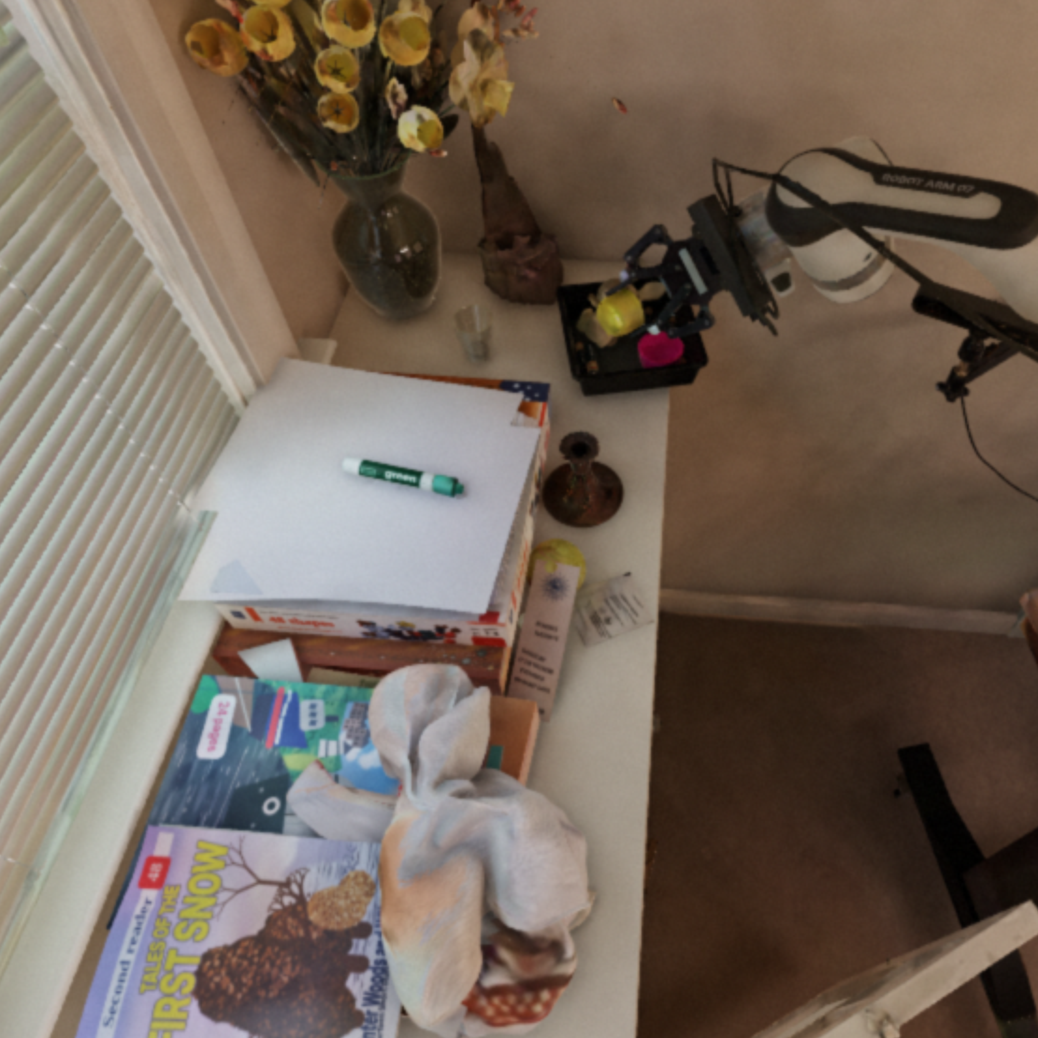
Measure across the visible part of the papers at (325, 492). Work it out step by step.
Actual size ~ 31.0 cm
Edges: (208, 475), (517, 522)
Size in the image = sqrt((517 - 208)**2 + (522 - 475)**2) = 313 px
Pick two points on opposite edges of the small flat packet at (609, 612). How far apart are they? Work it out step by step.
Actual size ~ 6.3 cm
Edges: (598, 581), (618, 635)
Size in the image = sqrt((618 - 598)**2 + (635 - 581)**2) = 58 px
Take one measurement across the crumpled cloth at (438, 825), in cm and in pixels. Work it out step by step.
Actual size ~ 27.3 cm
Edges: (370, 703), (546, 1015)
Size in the image = sqrt((546 - 370)**2 + (1015 - 703)**2) = 358 px
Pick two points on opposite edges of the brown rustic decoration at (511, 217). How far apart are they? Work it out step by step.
Actual size ~ 21.8 cm
Edges: (498, 147), (529, 304)
Size in the image = sqrt((529 - 498)**2 + (304 - 147)**2) = 160 px
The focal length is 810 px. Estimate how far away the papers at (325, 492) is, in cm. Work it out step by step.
Distance = focal length * actual size / size in the image = 810 * 31.0 / 313 = 80.2 cm
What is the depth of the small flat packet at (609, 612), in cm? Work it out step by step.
Distance = focal length * actual size / size in the image = 810 * 6.3 / 58 = 88.0 cm
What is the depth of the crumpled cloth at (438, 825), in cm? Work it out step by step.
Distance = focal length * actual size / size in the image = 810 * 27.3 / 358 = 61.8 cm
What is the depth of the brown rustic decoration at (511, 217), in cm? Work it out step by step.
Distance = focal length * actual size / size in the image = 810 * 21.8 / 160 = 110.4 cm
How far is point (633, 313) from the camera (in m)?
1.00
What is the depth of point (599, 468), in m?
0.95
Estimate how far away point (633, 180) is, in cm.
108.2
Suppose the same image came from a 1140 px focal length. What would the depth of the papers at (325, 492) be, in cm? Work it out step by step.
Distance = focal length * actual size / size in the image = 1140 * 31.0 / 313 = 112.9 cm
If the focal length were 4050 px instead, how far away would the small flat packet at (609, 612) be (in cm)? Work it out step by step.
Distance = focal length * actual size / size in the image = 4050 * 6.3 / 58 = 439.9 cm
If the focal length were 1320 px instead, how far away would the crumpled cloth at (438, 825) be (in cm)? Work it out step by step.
Distance = focal length * actual size / size in the image = 1320 * 27.3 / 358 = 100.7 cm
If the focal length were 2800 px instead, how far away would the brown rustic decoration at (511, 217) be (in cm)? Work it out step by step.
Distance = focal length * actual size / size in the image = 2800 * 21.8 / 160 = 381.5 cm
